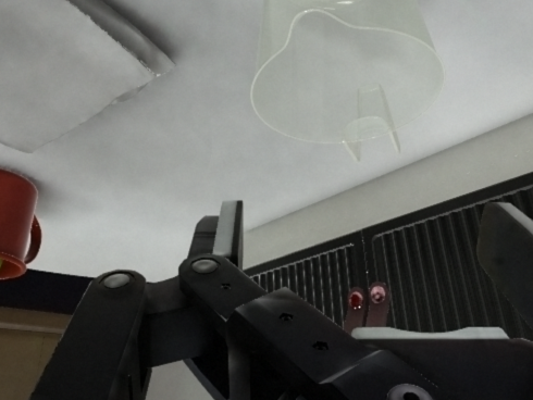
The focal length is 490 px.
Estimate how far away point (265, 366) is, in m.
0.091
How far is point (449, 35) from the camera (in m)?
0.305
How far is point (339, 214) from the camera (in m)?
0.498
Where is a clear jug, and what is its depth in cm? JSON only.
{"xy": [325, 54], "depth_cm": 26.7}
